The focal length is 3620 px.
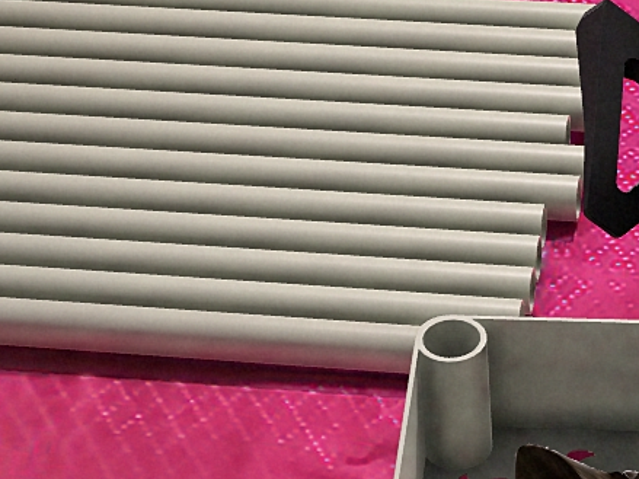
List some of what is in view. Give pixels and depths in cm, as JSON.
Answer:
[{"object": "white plastic tube", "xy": [207, 335], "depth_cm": 131.8}]

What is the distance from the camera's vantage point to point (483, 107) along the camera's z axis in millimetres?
1415

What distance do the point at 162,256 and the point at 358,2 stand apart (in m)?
0.173

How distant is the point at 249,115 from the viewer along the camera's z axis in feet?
4.652

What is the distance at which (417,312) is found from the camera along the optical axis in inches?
51.92

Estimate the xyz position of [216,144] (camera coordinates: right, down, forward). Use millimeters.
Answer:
(-40, -37, 1406)

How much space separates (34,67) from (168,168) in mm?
88

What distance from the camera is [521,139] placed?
1398 millimetres

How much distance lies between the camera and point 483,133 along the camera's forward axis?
1401mm

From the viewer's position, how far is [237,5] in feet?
4.847

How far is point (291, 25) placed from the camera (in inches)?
57.47

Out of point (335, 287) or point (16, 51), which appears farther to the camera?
point (16, 51)

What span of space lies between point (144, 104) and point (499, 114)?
141 mm

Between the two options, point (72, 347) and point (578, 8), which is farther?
point (578, 8)

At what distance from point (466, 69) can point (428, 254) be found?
113 millimetres

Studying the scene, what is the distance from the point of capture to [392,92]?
4.667 ft

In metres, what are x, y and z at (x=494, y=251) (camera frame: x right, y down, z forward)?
(0.065, 0.004, 1.343)
